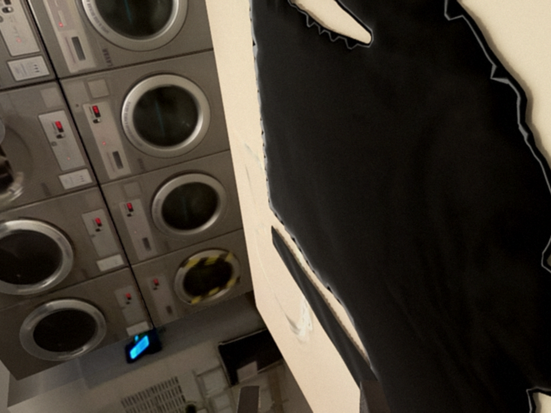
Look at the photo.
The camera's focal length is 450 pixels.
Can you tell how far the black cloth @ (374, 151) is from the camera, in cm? approximately 39.7 cm
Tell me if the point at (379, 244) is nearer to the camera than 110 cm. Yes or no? yes
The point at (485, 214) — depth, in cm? approximately 28.9 cm
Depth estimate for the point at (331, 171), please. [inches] approximately 19.6 in
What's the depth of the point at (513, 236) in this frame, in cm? approximately 27.2 cm
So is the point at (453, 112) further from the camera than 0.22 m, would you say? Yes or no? yes
